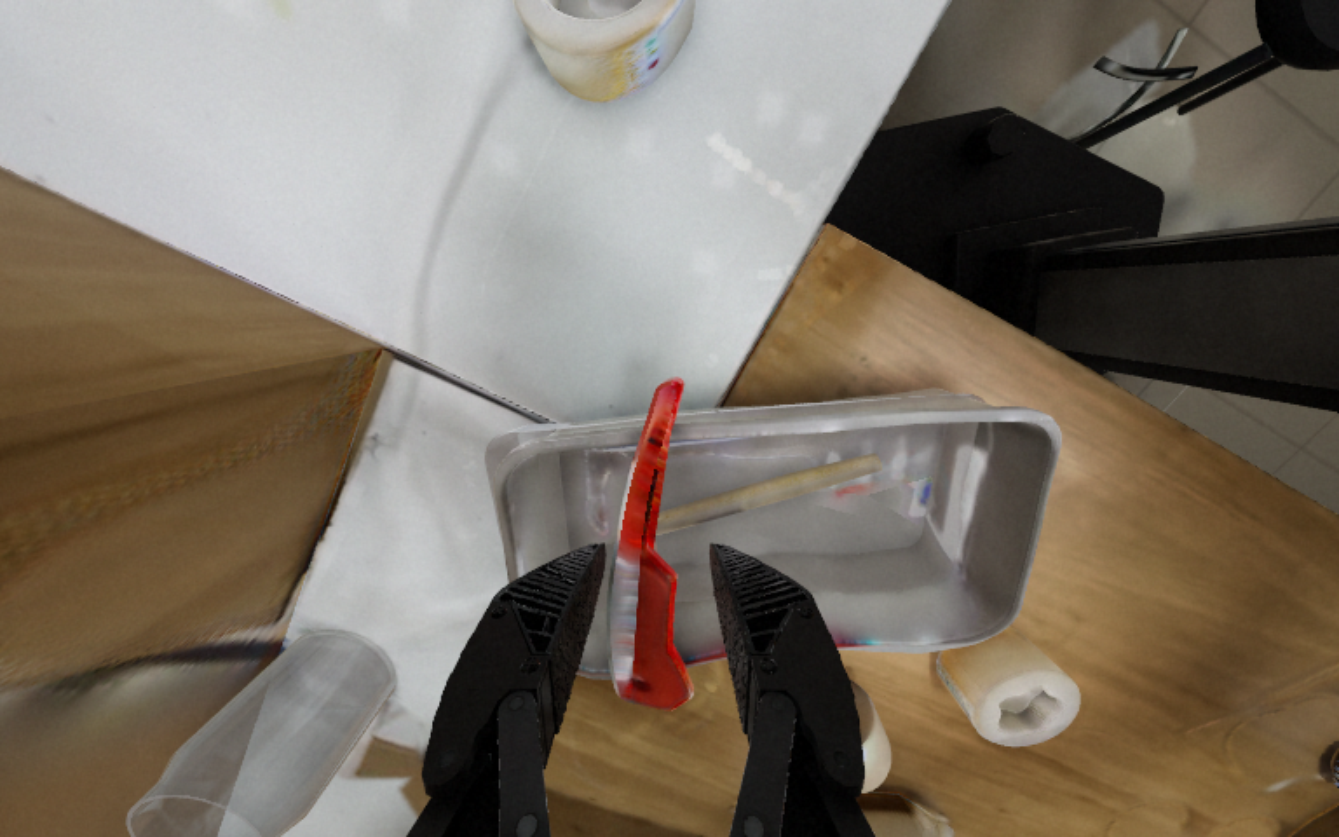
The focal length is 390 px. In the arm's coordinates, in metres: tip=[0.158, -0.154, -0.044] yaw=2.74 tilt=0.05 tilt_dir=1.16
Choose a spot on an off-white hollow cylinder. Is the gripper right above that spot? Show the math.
Off-white hollow cylinder: at (1036, 693)
Where the gripper would land: (659, 505)
Error right in the image ≈ 0.254 m
Error up in the image ≈ -0.152 m
Image right, in the arm's axes = (cos(yaw), sin(yaw)) = (cos(2.74), sin(2.74)) = (-0.920, 0.391)
Image up, in the arm's axes = (-sin(yaw), cos(yaw)) = (-0.391, -0.920)
Move = error right × image right + error up × image up = 0.254 × (-0.920, 0.391) + (-0.152) × (-0.391, -0.920) = (-0.174, 0.239) m
Goal = tip + move = (0.158, -0.154) + (-0.174, 0.239) = (-0.016, 0.085) m
Length of the move = √((-0.174)² + 0.239²) = 0.296 m
Lined up (within 0.02 m)? 0.296 ≥ 0.02, so no
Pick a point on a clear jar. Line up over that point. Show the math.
Clear jar: at (283, 729)
Where the gripper would land: (659, 505)
Error right in the image ≈ -0.213 m
Error up in the image ≈ -0.125 m
Image right, in the arm's axes = (cos(yaw), sin(yaw)) = (cos(2.74), sin(2.74)) = (-0.920, 0.391)
Image up, in the arm's axes = (-sin(yaw), cos(yaw)) = (-0.391, -0.920)
Move = error right × image right + error up × image up = -0.213 × (-0.920, 0.391) + (-0.125) × (-0.391, -0.920) = (0.245, 0.032) m
Goal = tip + move = (0.158, -0.154) + (0.245, 0.032) = (0.403, -0.122) m
Length of the move = √(0.245² + 0.032²) = 0.247 m
Lined up before moving (within 0.02 m)? 0.247 ≥ 0.02, so no
